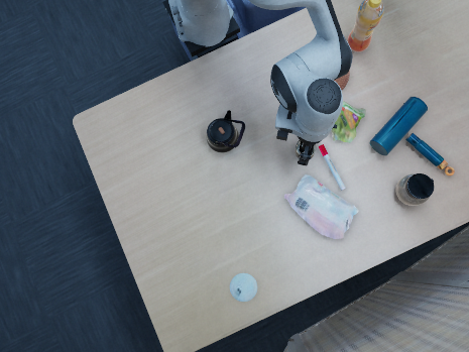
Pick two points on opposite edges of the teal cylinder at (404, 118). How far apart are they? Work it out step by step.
Physical span: about 18.6 cm
Edge pixels: (376, 151), (422, 100)
Apparent span = sqrt((422 - 376)^2 + (151 - 100)^2) = 69 px
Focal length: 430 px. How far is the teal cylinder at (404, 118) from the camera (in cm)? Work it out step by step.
Distance from the camera = focal length * physical span / apparent span = 430 * 18.6 / 69 = 115.9 cm
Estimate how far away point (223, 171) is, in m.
1.253
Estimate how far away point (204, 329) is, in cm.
117.2
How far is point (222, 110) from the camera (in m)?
1.289
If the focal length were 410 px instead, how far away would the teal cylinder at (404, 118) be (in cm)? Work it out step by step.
Distance from the camera = focal length * physical span / apparent span = 410 * 18.6 / 69 = 110.5 cm
